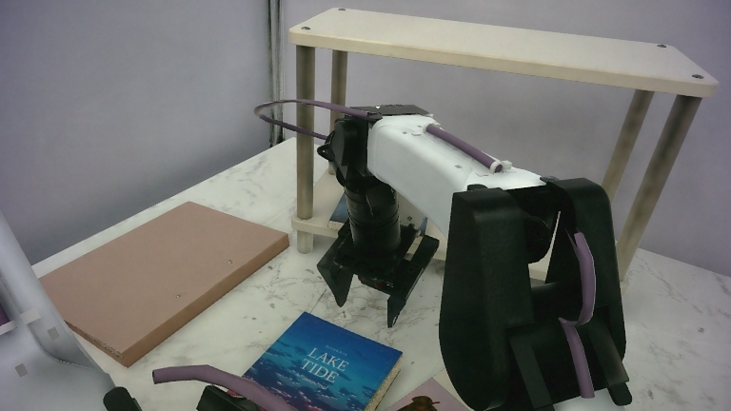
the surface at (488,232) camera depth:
10.1 inches
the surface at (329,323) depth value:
24.8 inches
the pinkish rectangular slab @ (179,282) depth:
27.2 inches
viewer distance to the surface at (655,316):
28.4 inches
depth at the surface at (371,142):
17.0 inches
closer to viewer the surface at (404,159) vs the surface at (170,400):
the surface at (404,159)
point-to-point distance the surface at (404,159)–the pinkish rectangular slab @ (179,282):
17.6 inches
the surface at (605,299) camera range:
11.1 inches
